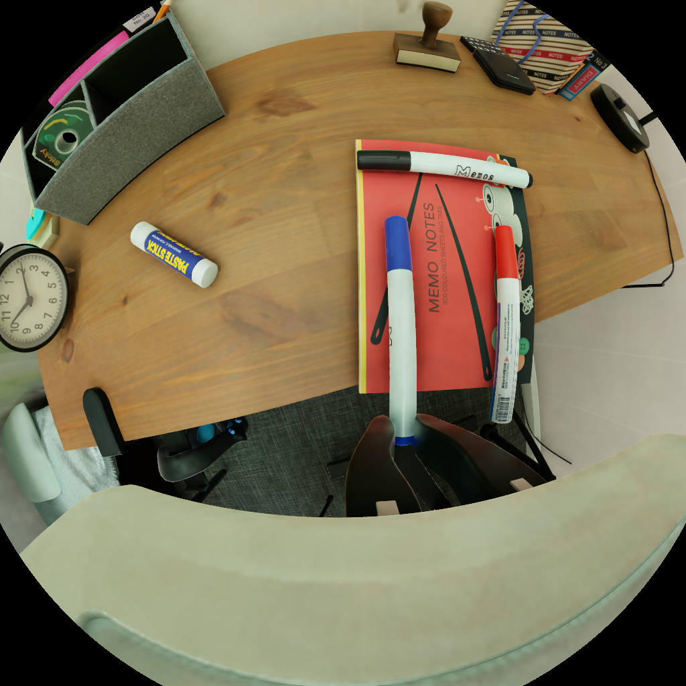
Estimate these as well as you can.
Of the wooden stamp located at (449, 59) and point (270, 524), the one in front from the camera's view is point (270, 524).
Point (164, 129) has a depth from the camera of 134 mm.
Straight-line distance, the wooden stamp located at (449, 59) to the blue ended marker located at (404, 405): 311 mm.
